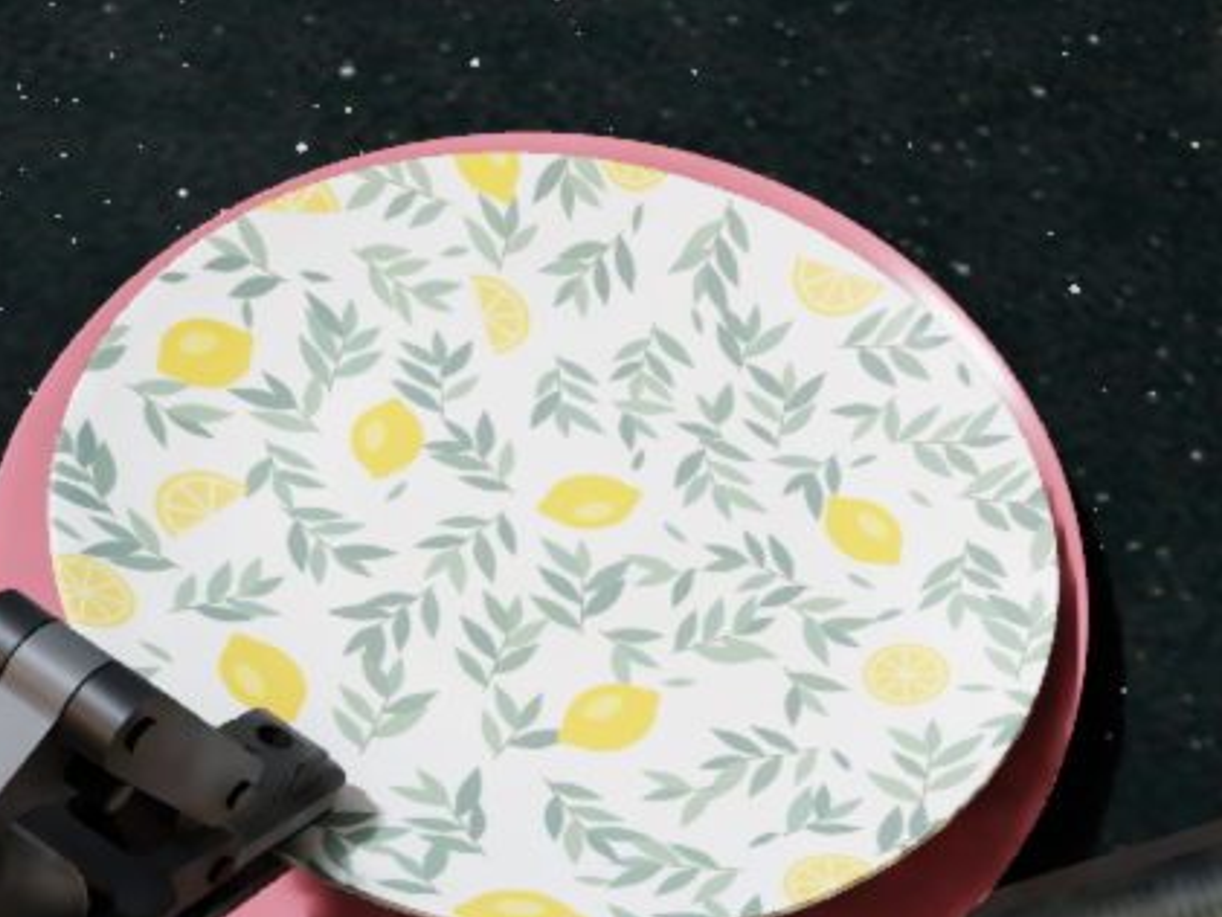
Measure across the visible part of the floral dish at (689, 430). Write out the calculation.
Physical size ≈ 19.6 cm
Opposite edges: (50, 548), (1055, 548)
Apparent size = 1055 - 50 = 1005 px
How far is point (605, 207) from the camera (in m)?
0.458
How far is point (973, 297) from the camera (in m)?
0.489
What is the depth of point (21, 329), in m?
0.449
